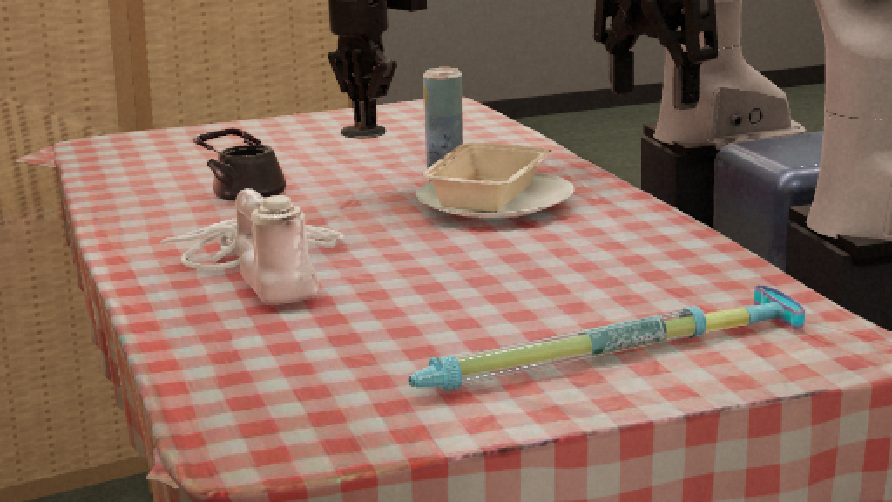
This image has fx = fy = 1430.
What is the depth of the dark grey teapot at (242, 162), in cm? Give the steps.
Real span ≈ 8.8 cm
Opposite edges: (214, 174), (273, 151)
Span in pixels = √((273 - 214)² + (174 - 151)²) = 63 px
Distance = focal length × real span / span in pixels = 1430 × 8.8 / 63 = 199.7 cm
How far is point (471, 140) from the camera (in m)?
2.229
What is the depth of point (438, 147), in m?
2.007
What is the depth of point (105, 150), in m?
2.270
